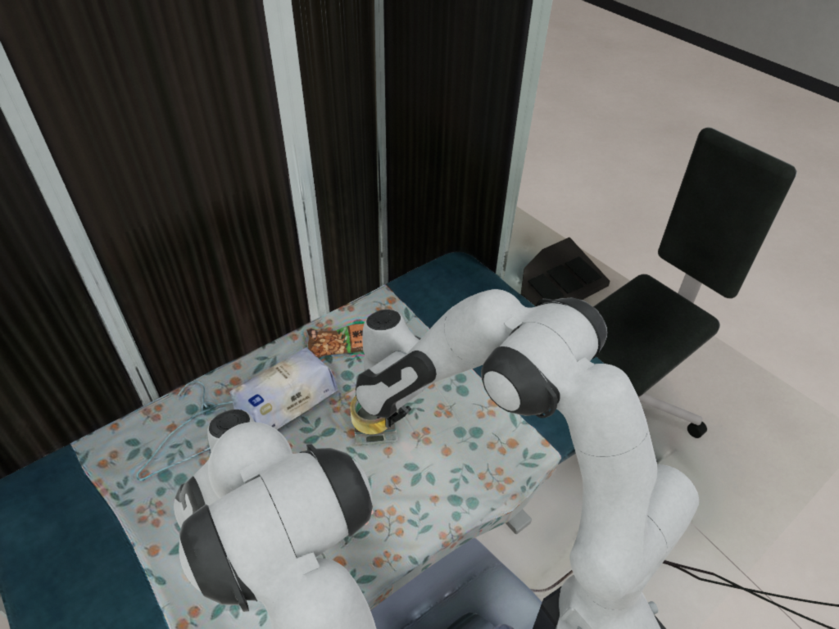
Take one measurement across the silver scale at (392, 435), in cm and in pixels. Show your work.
Actual span ≈ 9.8 cm
Opposite edges: (354, 436), (396, 432)
Apparent span = √((396 − 354)² + (436 − 432)²) = 42 px
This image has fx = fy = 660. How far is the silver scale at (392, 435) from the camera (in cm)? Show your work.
Distance = focal length × actual span / apparent span = 660 × 9.8 / 42 = 154.0 cm
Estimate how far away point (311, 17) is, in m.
1.511
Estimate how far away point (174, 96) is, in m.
1.408
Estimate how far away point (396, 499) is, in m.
1.464
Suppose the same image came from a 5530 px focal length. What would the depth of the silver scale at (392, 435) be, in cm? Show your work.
Distance = focal length × actual span / apparent span = 5530 × 9.8 / 42 = 1290.3 cm
